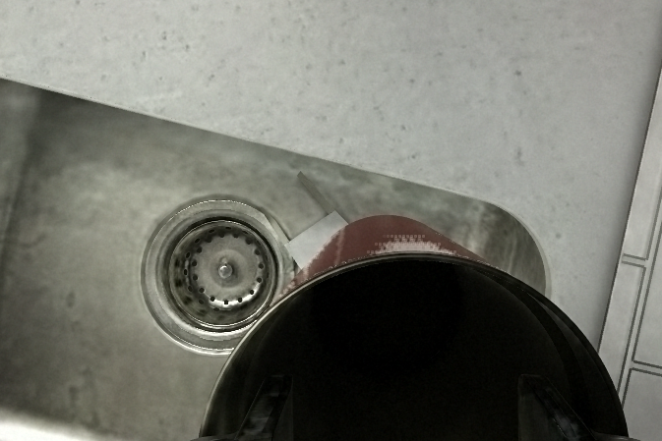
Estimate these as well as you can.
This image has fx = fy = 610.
The true width of the sink drain strainer @ (210,286) is 8 cm.
The scene depth at the sink drain strainer @ (210,286) is 48 cm.
